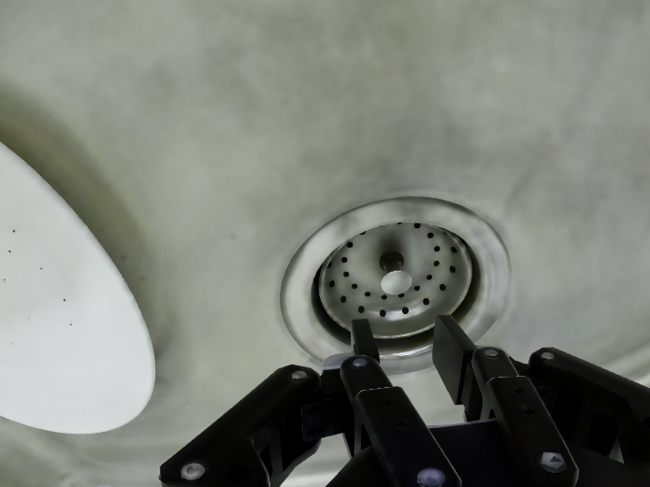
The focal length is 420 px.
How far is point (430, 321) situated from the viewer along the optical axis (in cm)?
22.7

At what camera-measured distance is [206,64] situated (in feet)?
0.420

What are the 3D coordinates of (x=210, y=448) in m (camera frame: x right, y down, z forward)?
(-0.025, 0.045, 0.081)

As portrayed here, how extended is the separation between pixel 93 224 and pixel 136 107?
2.33 inches

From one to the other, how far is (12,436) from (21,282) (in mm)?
209

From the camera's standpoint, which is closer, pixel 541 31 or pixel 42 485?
pixel 541 31

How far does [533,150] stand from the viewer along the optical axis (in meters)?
0.150

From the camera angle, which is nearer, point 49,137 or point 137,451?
point 49,137

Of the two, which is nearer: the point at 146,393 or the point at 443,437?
the point at 443,437

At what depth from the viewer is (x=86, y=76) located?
12.5 cm

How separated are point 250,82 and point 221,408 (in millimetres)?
195

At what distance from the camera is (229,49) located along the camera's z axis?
12.6cm

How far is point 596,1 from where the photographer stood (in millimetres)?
112

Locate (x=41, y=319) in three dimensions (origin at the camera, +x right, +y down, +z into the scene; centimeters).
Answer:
(-15.3, 4.0, 18.6)

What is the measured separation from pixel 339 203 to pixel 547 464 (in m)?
0.122

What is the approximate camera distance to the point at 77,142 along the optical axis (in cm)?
14.0

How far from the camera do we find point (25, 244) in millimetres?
155
